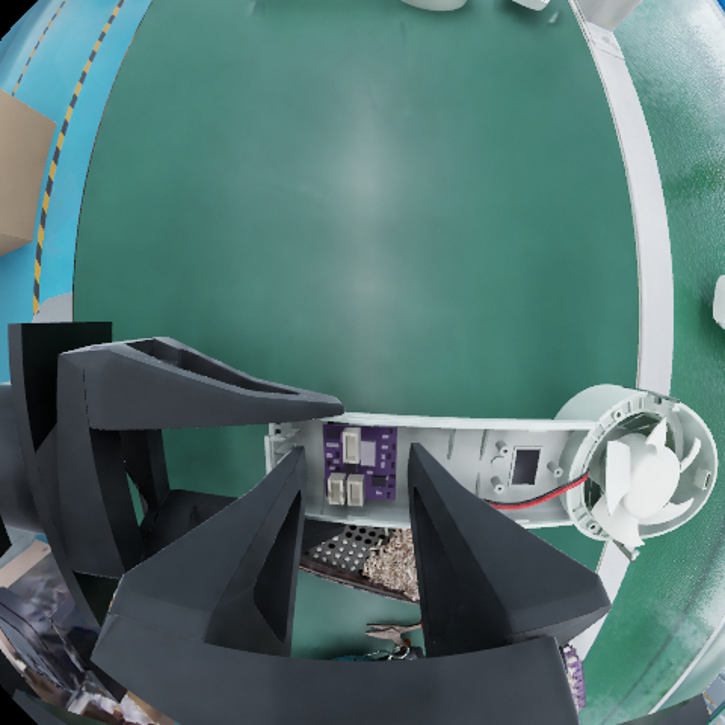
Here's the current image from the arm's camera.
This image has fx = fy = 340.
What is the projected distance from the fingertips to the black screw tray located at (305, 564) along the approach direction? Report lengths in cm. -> ~1.6 centimeters.
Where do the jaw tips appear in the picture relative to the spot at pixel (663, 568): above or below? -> Above.
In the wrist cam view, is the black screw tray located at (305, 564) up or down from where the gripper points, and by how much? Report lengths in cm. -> Down 10.5 centimeters.
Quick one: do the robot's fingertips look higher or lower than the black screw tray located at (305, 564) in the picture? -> Higher.
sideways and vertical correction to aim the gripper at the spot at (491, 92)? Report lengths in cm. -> Right 8.9 centimeters, then up 16.0 centimeters.
